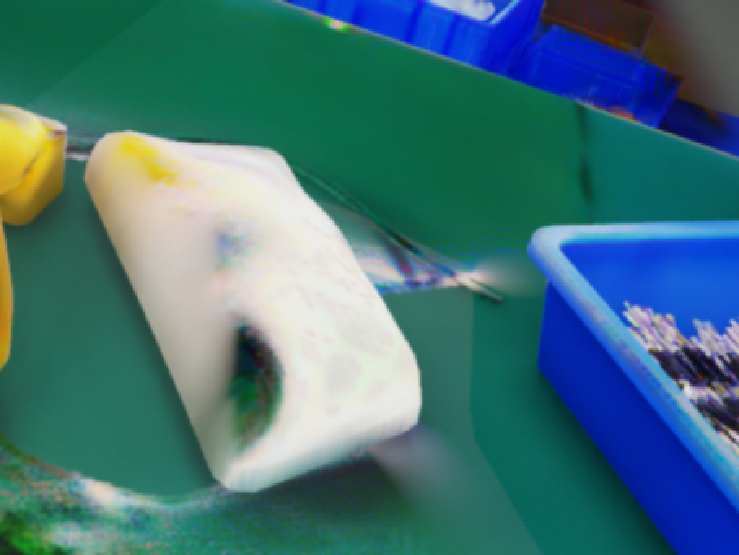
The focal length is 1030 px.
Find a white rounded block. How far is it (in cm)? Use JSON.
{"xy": [254, 287], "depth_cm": 43.0}
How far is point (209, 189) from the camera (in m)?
0.476
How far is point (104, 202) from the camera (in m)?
0.506
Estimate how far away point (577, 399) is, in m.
0.497
